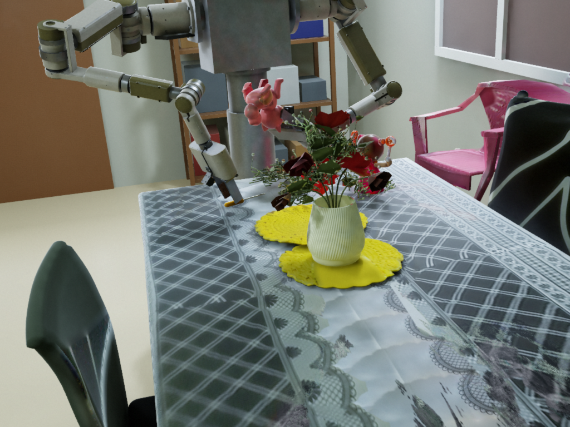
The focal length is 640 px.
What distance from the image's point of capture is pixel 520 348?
106.4cm

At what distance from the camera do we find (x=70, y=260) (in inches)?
50.34

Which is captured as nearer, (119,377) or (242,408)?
(242,408)

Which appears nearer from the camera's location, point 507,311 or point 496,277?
point 507,311

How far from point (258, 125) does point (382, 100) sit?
0.436m

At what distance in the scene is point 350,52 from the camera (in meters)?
2.276

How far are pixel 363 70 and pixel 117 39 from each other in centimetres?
84.3

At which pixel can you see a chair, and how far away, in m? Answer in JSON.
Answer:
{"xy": [87, 328], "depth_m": 1.235}

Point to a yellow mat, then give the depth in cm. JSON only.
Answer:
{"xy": [368, 266], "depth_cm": 137.7}

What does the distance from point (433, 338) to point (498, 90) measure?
4.684ft

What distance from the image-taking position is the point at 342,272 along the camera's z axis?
4.463 ft

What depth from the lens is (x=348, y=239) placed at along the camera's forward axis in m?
1.357

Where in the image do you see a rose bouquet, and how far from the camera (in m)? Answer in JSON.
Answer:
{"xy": [320, 173], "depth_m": 1.362}

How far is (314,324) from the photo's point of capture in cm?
118.0

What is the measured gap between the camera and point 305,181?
1343mm

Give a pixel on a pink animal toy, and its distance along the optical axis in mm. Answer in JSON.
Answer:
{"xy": [271, 118], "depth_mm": 1812}

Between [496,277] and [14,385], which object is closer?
[496,277]

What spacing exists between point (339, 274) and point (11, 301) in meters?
2.202

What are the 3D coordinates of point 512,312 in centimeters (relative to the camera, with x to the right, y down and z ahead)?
(41.5, 18.0, 117.5)

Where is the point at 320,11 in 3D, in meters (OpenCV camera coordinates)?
(0.118, -0.674, 2.153)

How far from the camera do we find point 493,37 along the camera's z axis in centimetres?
274.2
